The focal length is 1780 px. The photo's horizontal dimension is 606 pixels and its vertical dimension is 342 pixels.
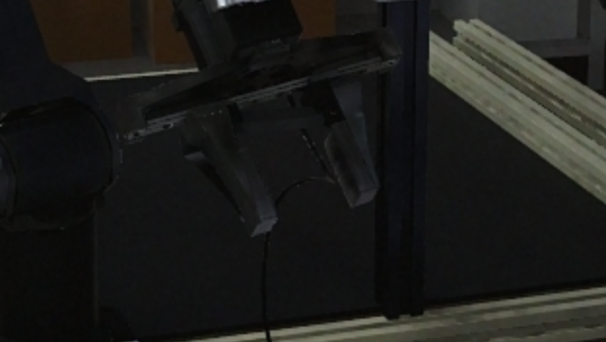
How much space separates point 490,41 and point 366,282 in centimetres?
65.0

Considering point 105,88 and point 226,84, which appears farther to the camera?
point 105,88

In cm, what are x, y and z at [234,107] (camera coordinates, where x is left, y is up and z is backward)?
(3.7, 3.4, -95.2)

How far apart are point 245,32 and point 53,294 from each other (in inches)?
12.95

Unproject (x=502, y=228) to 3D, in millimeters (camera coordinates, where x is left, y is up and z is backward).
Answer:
(-170, -49, -1525)

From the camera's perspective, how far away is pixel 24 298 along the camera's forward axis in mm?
1194

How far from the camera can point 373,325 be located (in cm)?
135.7

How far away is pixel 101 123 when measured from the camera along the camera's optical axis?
1209mm

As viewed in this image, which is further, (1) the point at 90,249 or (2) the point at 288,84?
(1) the point at 90,249

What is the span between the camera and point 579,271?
1436mm

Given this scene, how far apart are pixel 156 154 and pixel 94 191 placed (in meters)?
0.500

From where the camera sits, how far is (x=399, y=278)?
1.351 meters

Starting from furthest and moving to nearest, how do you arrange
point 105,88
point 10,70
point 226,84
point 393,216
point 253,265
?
1. point 105,88
2. point 253,265
3. point 393,216
4. point 10,70
5. point 226,84

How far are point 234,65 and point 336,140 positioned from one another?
6.9 cm

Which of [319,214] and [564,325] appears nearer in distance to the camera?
[564,325]

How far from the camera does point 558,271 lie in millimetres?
1436

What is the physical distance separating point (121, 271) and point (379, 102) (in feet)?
0.880

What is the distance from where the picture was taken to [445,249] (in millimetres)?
1480

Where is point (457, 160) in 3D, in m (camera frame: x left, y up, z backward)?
(-0.147, 0.010, -1.692)

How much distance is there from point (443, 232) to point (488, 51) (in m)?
0.523

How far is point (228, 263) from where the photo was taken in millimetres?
1453

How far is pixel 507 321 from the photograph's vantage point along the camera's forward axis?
4.492 ft

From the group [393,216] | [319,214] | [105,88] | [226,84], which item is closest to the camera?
[226,84]
